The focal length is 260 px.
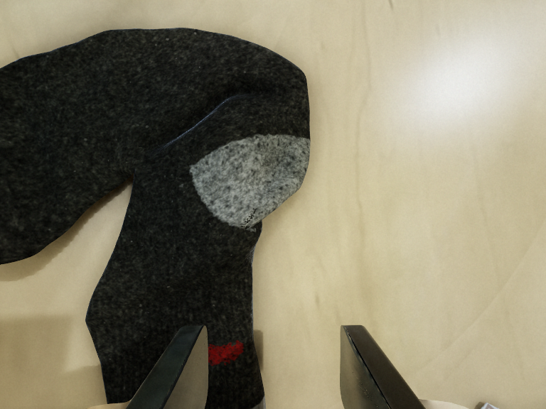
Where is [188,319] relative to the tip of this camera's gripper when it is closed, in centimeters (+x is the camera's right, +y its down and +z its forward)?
(-3.4, 0.2, 2.9)

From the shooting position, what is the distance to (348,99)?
0.119 metres

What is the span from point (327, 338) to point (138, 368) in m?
0.082

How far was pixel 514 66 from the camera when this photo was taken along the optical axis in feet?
0.388

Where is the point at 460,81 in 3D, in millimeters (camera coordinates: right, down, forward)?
(85, -56, 118)

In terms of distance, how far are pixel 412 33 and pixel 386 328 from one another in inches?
5.29

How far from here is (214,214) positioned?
100mm

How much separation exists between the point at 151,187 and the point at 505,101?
0.524 feet

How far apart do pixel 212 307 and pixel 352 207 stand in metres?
0.074

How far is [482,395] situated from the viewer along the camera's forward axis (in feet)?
0.385

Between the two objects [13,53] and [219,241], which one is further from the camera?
[13,53]

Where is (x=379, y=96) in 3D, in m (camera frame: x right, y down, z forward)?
(0.049, -0.049, 0.119)

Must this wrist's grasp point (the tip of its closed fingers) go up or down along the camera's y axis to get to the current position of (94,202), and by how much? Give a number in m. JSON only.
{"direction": "up", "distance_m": 0.045}

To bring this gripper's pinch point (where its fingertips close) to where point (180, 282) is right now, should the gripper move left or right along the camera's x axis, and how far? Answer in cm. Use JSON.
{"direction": "left", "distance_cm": 3.7}

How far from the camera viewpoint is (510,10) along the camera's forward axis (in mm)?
118

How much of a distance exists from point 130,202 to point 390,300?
12.2 cm

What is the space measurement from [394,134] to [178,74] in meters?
0.098

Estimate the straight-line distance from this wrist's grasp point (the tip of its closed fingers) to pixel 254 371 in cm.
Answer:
3.8

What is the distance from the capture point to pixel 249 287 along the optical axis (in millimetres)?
109

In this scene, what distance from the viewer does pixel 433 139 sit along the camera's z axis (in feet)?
0.388

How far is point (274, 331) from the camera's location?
0.119 metres

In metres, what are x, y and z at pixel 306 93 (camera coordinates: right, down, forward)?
(0.014, -0.047, 0.110)

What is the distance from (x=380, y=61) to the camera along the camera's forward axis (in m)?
0.119
